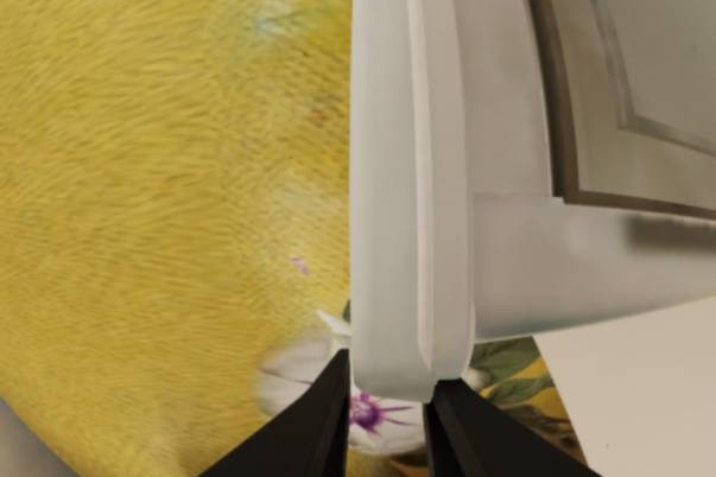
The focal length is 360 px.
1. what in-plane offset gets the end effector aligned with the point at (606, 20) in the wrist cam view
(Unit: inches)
right 2.8 inches, up 4.6 inches
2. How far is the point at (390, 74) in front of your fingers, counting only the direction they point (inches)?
0.2 inches
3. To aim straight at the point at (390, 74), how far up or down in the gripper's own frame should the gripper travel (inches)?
up 3.5 inches
